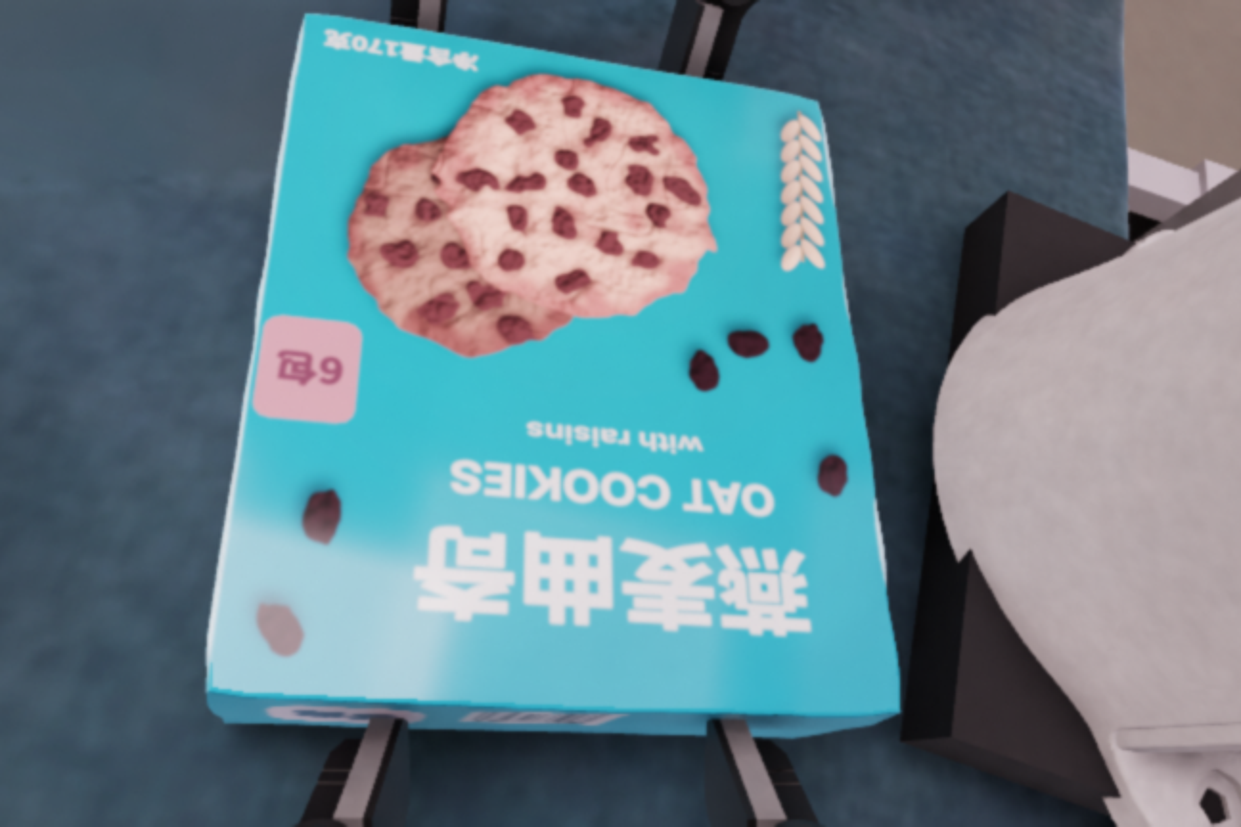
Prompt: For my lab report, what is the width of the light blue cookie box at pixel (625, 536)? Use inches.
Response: roughly 5.2 inches

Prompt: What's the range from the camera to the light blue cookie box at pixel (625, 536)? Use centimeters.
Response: roughly 18.7 centimeters

